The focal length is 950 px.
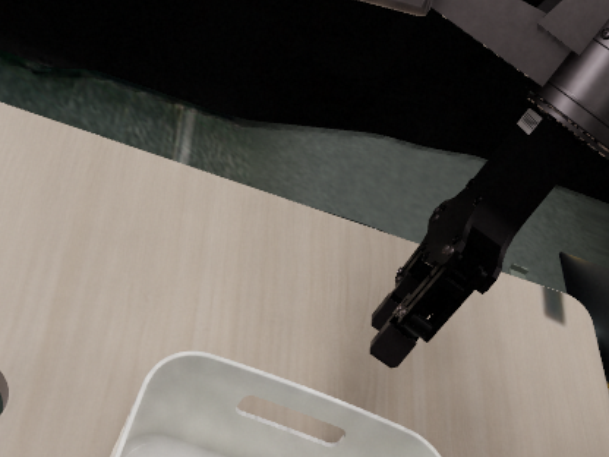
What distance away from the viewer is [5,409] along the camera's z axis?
580 mm

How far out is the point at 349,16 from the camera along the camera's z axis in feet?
5.453

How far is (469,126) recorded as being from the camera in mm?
1984

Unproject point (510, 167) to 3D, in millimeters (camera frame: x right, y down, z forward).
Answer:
(102, -30, 468)

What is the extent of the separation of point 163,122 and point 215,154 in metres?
0.112

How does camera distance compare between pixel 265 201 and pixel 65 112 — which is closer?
pixel 265 201

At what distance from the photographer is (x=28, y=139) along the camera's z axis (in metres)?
0.722

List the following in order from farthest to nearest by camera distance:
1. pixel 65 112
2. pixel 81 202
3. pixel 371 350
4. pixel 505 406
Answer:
pixel 65 112 → pixel 505 406 → pixel 81 202 → pixel 371 350

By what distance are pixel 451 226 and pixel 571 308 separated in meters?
0.432

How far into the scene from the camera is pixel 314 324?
28.76 inches

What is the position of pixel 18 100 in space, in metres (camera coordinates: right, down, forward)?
(-0.484, -0.217, 1.611)

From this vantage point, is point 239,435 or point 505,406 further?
point 505,406

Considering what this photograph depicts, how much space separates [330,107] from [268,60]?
0.203m

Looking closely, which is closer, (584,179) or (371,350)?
(371,350)

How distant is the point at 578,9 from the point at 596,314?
1.564 meters

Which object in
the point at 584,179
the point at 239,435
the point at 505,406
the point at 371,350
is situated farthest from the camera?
the point at 584,179

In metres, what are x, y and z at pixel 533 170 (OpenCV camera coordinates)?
(0.113, -0.029, 0.468)

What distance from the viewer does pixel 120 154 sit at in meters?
0.754

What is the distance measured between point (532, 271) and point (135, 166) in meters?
1.324

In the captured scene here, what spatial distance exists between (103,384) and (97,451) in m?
0.048

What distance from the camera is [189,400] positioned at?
0.578 m

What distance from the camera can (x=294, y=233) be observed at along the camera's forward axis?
2.571 ft

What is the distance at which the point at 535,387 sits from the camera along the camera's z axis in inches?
31.22
